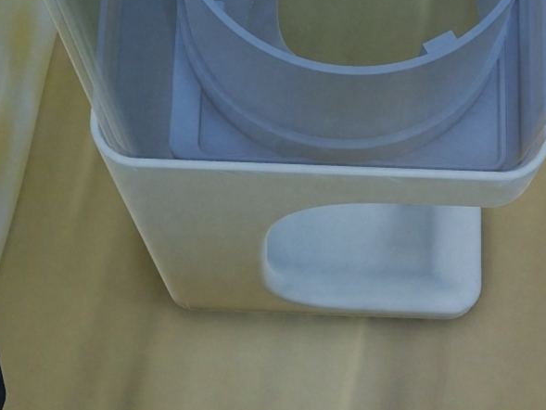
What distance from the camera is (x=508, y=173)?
10.24 inches

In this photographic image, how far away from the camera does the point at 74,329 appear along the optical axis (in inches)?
17.41

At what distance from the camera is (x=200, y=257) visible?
351 mm

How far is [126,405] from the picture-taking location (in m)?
0.433

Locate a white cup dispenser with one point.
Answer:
(393, 254)

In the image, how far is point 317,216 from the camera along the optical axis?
1.458ft

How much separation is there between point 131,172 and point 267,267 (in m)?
0.119

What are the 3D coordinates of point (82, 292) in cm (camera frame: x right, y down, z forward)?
(-8.0, 3.7, 44.7)

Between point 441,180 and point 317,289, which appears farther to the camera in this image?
point 317,289

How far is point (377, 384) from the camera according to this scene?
1.427ft

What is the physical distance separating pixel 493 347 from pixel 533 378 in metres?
0.021

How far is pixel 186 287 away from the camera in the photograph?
39.8 centimetres

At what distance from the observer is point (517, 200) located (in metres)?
0.457

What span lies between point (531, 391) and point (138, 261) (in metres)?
0.173

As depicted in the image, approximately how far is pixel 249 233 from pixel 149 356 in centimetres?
13.9

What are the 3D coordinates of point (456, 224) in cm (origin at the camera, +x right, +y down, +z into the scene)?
(7.6, 0.8, 43.9)
